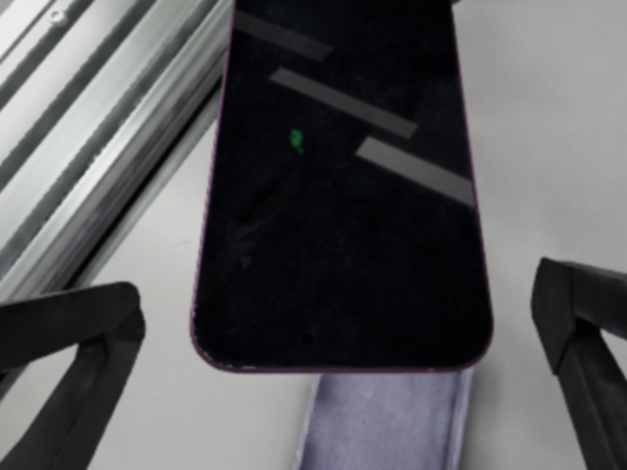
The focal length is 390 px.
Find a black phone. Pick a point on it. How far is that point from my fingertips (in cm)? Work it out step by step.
Where the fingertips would meet: at (342, 306), depth ≈ 9.7 cm
Black phone: at (304, 95), depth ≈ 11.3 cm
Forward = object depth - fingertip depth = 11.3 - 9.7 = 1.6 cm
Right of the fingertips ≈ -1.1 cm
Down from the fingertips ≈ -5.8 cm
Total distance = √(forward² + right² + down²) = √(1.6² + (-1.1)² + (-5.8)²) = 6.1 cm
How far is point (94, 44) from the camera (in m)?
0.22
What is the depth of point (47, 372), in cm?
19.9
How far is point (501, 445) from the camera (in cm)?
19.9
